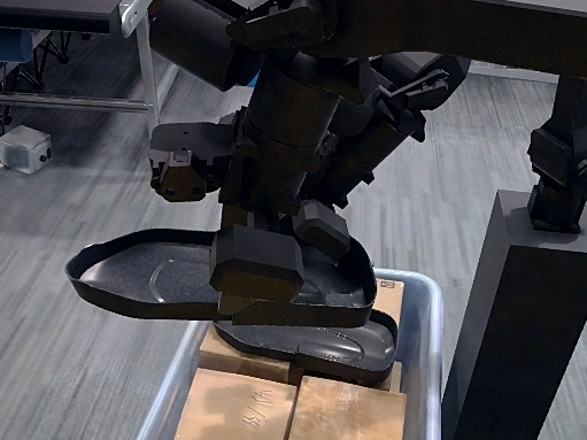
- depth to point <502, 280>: 93.2 cm.
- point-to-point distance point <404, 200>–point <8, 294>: 137.5 cm.
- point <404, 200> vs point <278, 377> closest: Point <278, 377>.
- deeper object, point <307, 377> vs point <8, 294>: Point <8, 294>.
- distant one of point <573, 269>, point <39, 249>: Point <39, 249>.
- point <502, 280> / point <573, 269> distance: 9.7 cm.
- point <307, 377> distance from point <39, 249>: 138.1 cm.
